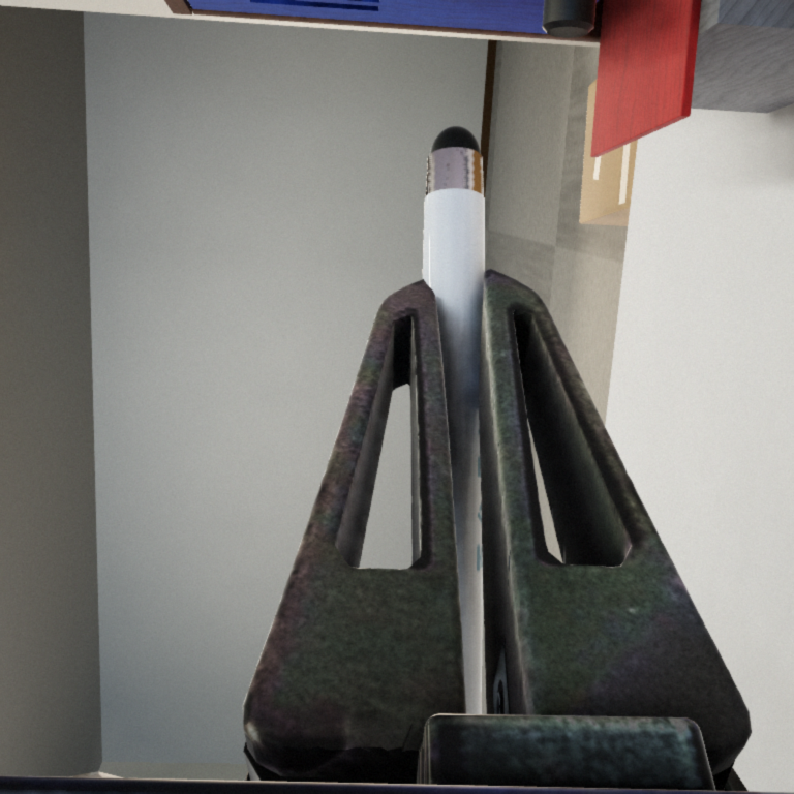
**Question:** In the direction the gripper is pointing, how far off is the board at pixel [662, 52]? No need to be exact.
**Answer:** 10 in

